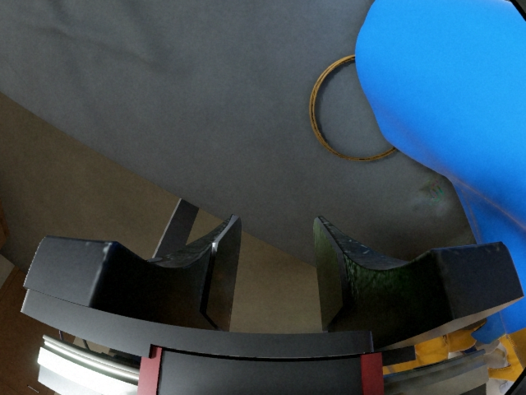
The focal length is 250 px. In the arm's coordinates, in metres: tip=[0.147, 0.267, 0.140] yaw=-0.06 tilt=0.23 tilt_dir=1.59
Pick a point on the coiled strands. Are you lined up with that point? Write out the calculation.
Coiled strands: pixel (311, 99)
Going straight down, the gripper lands at: (278, 121)
Error right in the image ≈ 0.033 m
Error up in the image ≈ 0.026 m
Image right, in the arm's axes = (cos(yaw), sin(yaw)) = (cos(-0.06), sin(-0.06)) = (0.998, -0.060)
Image up, in the arm's axes = (-sin(yaw), cos(yaw)) = (0.060, 0.998)
Move = error right * image right + error up * image up = 0.033 * (0.998, -0.060) + 0.026 * (0.060, 0.998) = (0.034, 0.024) m
Goal = tip + move = (0.147, 0.267) + (0.034, 0.024) = (0.181, 0.291) m
Length of the move = sqrt(0.034^2 + 0.024^2) = 0.042 m
Lined up (within 0.02 m)? 0.042 >= 0.02, so no
